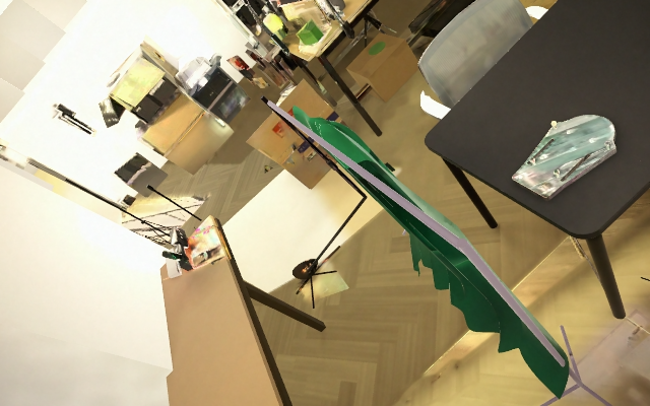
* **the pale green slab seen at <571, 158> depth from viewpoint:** 41.6 inches
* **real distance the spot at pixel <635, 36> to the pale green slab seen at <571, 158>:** 18.4 inches
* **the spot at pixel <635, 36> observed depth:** 45.4 inches
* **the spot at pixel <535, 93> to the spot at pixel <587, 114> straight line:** 7.5 inches
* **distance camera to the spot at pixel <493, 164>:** 48.1 inches
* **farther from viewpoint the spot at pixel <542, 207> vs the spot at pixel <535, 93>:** The spot at pixel <535, 93>
